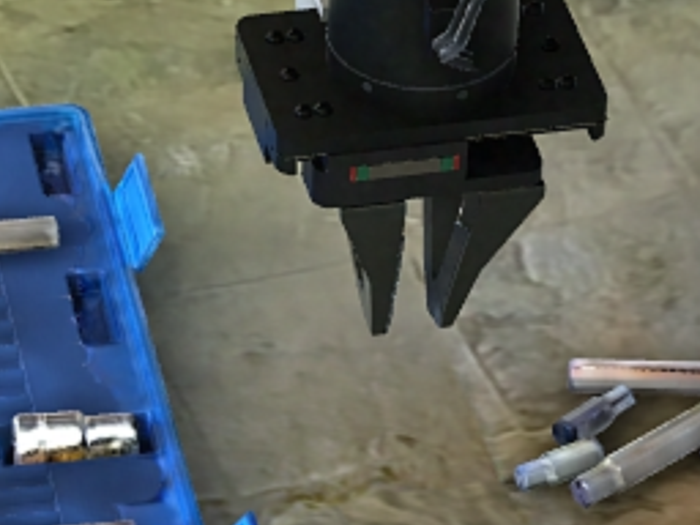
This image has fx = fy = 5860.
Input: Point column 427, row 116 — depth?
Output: approx. 1.74 m
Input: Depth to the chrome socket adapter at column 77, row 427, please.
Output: approx. 1.86 m
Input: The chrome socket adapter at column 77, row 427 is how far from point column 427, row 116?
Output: approx. 0.18 m
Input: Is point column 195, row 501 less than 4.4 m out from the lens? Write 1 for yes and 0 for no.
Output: 1
